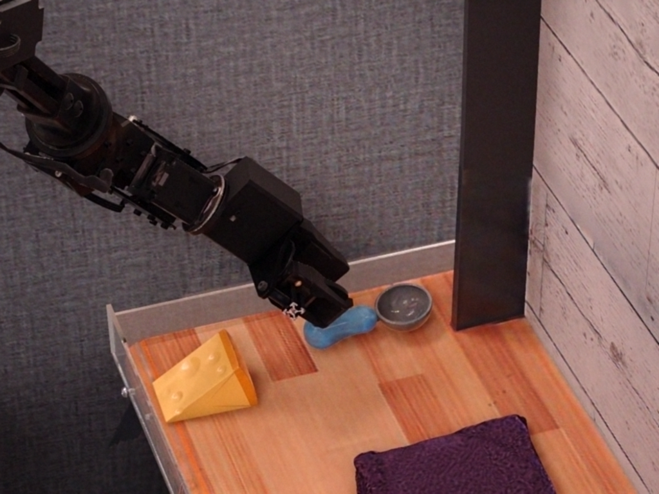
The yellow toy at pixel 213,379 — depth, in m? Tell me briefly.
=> About 1.34 meters.
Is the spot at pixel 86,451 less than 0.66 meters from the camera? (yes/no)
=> no
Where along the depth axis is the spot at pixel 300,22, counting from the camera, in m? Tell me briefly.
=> About 1.38 meters from the camera.
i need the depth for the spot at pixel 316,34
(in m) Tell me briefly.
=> Depth: 1.39 meters.
